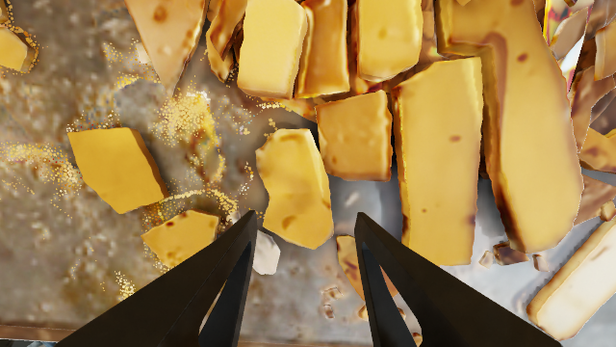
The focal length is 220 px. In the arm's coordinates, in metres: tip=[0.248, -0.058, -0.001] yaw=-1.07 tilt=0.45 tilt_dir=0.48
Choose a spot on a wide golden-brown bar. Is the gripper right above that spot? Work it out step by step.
Wide golden-brown bar: pixel (448, 97)
Where the gripper would land: (304, 204)
Error right in the image ≈ 0.080 m
Error up in the image ≈ 0.067 m
Image right, in the arm's axes = (cos(yaw), sin(yaw)) = (cos(-1.07), sin(-1.07)) = (0.480, -0.877)
Image up, in the arm's axes = (-sin(yaw), cos(yaw)) = (0.877, 0.480)
Move = error right * image right + error up * image up = 0.080 * (0.480, -0.877) + 0.067 * (0.877, 0.480) = (0.097, -0.038) m
Goal = tip + move = (0.248, -0.058) + (0.097, -0.038) = (0.345, -0.096) m
Length of the move = sqrt(0.097^2 + (-0.038)^2) = 0.104 m
Lined up (within 0.02 m)? 0.104 >= 0.02, so no
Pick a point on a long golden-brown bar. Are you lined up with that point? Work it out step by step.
Long golden-brown bar: pixel (541, 136)
Where the gripper would land: (304, 204)
Error right in the image ≈ 0.139 m
Error up in the image ≈ 0.047 m
Image right, in the arm's axes = (cos(yaw), sin(yaw)) = (cos(-1.07), sin(-1.07)) = (0.480, -0.877)
Image up, in the arm's axes = (-sin(yaw), cos(yaw)) = (0.877, 0.480)
Move = error right * image right + error up * image up = 0.139 * (0.480, -0.877) + 0.047 * (0.877, 0.480) = (0.108, -0.099) m
Goal = tip + move = (0.248, -0.058) + (0.108, -0.099) = (0.356, -0.157) m
Length of the move = sqrt(0.108^2 + (-0.099)^2) = 0.147 m
Lined up (within 0.02 m)? 0.147 >= 0.02, so no
